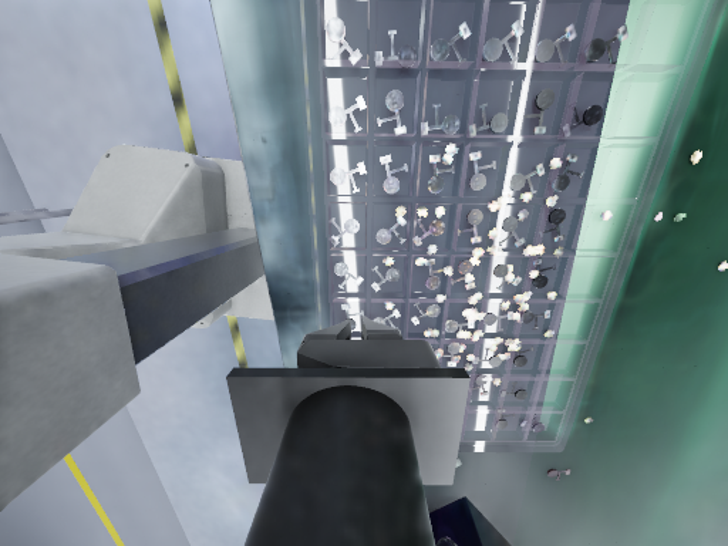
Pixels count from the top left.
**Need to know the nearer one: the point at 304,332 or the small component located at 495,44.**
the small component located at 495,44

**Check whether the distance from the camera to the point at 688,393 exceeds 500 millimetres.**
nope

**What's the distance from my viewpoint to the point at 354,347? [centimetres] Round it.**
12 centimetres

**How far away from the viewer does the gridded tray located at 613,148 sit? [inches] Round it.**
7 inches

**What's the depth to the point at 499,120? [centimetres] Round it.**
16 centimetres

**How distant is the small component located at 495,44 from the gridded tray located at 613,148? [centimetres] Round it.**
12 centimetres

